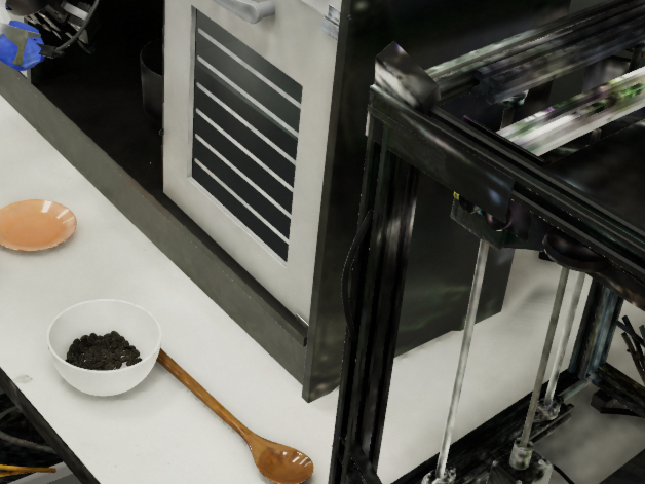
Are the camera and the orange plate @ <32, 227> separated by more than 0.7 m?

Yes

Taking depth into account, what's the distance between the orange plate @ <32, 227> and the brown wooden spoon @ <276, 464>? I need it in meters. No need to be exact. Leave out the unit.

0.5

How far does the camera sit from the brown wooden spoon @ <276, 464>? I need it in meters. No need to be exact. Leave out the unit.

1.2

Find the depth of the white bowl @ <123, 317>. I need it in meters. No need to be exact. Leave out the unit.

1.3

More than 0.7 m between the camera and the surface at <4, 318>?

Yes

